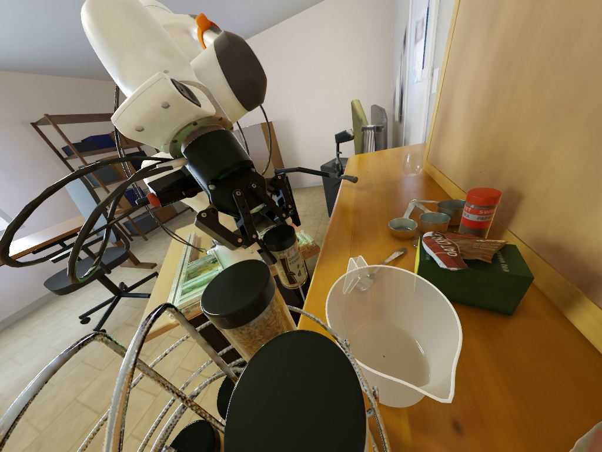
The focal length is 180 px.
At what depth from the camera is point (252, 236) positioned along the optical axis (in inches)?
8.79

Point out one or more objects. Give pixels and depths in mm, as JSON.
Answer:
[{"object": "spice jar", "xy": [291, 265], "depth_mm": 241}, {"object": "metal measuring cups", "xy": [398, 226], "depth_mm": 501}, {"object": "clear glass", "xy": [412, 161], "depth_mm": 745}, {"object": "wire spice rack", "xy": [6, 423], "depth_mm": 45}]

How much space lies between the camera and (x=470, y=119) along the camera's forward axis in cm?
48.5

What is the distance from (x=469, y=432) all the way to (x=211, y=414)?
4.115ft

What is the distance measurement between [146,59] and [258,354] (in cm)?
29.3

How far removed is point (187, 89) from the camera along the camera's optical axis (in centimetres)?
18.0

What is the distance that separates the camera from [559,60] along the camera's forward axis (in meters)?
0.267

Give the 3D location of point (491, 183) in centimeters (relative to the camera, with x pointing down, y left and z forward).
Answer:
(-9.4, -42.5, 40.0)

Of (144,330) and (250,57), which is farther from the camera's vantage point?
(250,57)

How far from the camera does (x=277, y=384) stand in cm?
6.1

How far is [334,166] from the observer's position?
2.518 ft

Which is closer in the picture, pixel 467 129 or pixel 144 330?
pixel 144 330

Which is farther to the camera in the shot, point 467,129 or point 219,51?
point 467,129

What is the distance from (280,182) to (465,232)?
15.93 inches

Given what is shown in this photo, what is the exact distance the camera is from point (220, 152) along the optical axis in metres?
0.206

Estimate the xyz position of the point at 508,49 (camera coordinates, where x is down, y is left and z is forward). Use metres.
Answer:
(-0.355, -0.418, 0.361)

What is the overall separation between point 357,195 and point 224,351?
700 millimetres

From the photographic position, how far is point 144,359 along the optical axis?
128.9cm
